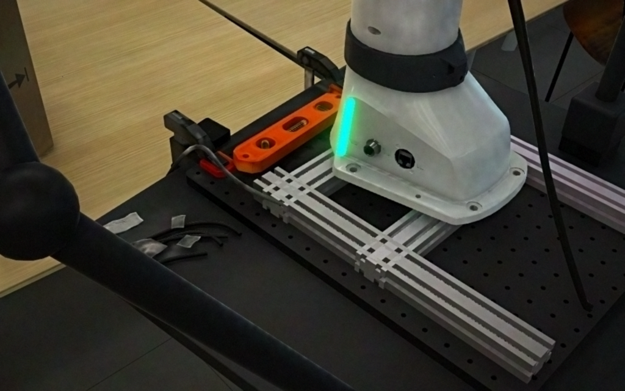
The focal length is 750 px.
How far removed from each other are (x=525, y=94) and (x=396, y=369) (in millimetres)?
523

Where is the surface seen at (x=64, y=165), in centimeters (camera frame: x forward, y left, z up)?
(109.7, 36.3, 4.3)

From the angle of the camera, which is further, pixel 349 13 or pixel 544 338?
pixel 349 13

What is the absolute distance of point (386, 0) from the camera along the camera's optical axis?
0.692 m

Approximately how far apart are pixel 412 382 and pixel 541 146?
0.774ft

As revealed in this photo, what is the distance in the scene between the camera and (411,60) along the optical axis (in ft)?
2.364

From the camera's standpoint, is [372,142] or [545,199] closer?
[372,142]

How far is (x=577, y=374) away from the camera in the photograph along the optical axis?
682 millimetres

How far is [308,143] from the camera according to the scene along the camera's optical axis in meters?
0.922

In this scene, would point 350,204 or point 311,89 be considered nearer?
point 350,204

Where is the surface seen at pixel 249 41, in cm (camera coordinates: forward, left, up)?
(139.3, 11.7, 28.6)

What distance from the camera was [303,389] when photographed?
0.443 meters

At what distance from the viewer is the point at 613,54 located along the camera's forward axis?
866 millimetres

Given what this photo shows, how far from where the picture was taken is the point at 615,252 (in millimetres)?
793

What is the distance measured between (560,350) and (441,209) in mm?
174

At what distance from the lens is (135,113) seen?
3.952 feet

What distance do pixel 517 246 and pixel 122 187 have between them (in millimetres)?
559
